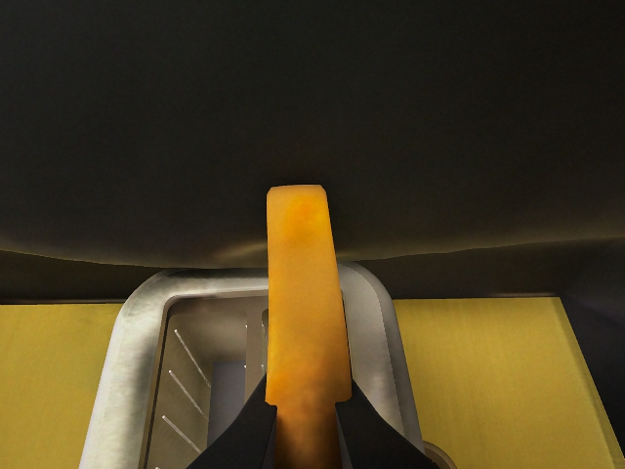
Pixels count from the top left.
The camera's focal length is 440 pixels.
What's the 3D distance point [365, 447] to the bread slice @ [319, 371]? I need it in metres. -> Best guess: 0.022 metres.
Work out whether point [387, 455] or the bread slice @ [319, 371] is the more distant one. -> The bread slice @ [319, 371] is deeper.
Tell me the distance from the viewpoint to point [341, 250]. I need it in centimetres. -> Roughly 17.8 centimetres.
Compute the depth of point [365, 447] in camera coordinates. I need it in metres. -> I'd say 0.069 metres.
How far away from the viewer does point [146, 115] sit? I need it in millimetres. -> 123 millimetres, roughly.
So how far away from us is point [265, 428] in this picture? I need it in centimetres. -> It's roughly 7.6 centimetres from the lens.
